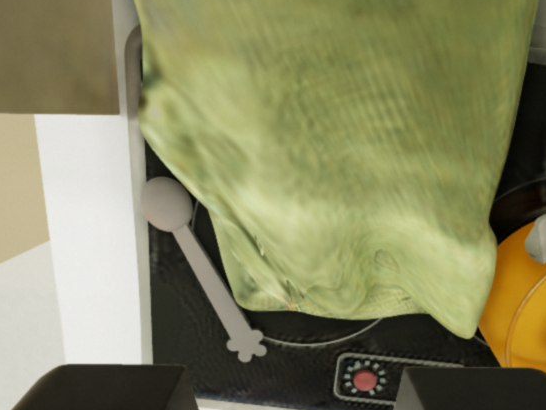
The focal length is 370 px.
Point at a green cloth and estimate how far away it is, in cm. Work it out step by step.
Pixel: (273, 73)
Endpoints: (140, 126), (511, 135)
Size in the image = sqrt((511 - 140)^2 + (135 - 126)^2) = 371 px
Real size: about 15.3 cm
Distance = focal length * real size / size in the image = 370 * 15.3 / 371 = 15.3 cm
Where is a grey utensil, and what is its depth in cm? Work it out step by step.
Pixel: (167, 200)
Endpoints: (151, 179), (261, 355)
Size in the image = sqrt((261 - 151)^2 + (355 - 179)^2) = 208 px
Real size: about 10.3 cm
Distance = focal length * real size / size in the image = 370 * 10.3 / 208 = 18.3 cm
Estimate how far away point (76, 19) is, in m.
0.132
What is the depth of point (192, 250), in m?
0.179
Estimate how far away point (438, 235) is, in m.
0.153
